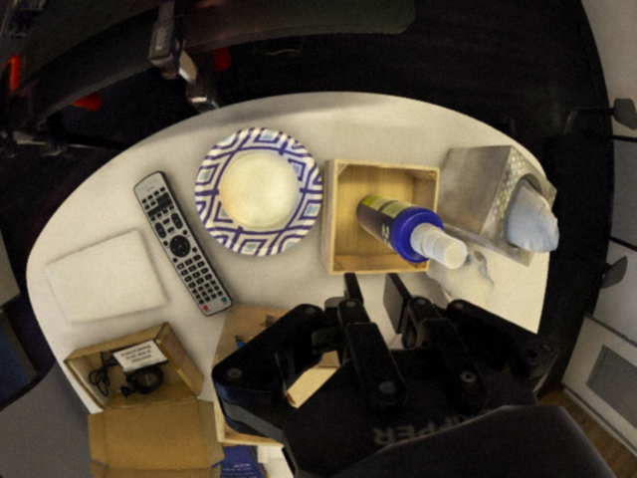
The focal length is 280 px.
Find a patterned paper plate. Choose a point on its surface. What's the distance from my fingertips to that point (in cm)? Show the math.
Where the fingertips would meet: pixel (368, 286), depth ≈ 16.8 cm
Patterned paper plate: pixel (251, 178), depth ≈ 33.4 cm
Ahead = object depth - fingertip depth = 33.4 - 16.8 = 16.6 cm
Right of the fingertips ≈ -11.6 cm
Down from the fingertips ≈ -10.5 cm
Total distance = √(ahead² + right² + down²) = √(16.6² + (-11.6)² + (-10.5)²) = 22.8 cm
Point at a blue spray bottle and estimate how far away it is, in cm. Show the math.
Position in the image: (392, 215)
Edge pixels: (386, 244), (408, 203)
Apparent span = √((408 - 386)² + (244 - 203)²) = 47 px
True span ≈ 4.6 cm
Depth = focal length × true span / apparent span = 280 × 4.6 / 47 = 27.4 cm
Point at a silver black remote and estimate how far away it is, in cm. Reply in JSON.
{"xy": [163, 222], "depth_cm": 31.2}
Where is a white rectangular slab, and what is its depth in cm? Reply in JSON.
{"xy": [86, 282], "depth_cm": 32.5}
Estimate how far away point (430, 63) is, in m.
1.019
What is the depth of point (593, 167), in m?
0.619
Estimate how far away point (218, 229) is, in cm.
31.1
